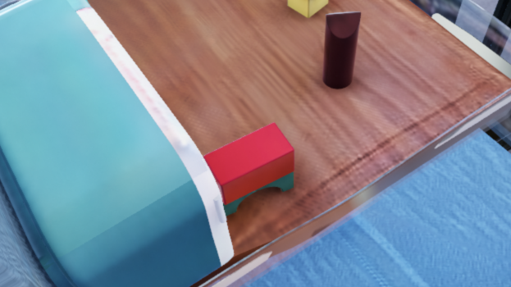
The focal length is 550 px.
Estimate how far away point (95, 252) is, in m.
0.293
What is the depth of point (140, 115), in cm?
31.6
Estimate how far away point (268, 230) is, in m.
0.430
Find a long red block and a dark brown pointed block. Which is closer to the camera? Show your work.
Long red block: at (247, 163), depth ≈ 39.6 cm
Dark brown pointed block: at (336, 62), depth ≈ 47.0 cm
Comparison: 39.6 < 47.0
Closer: long red block
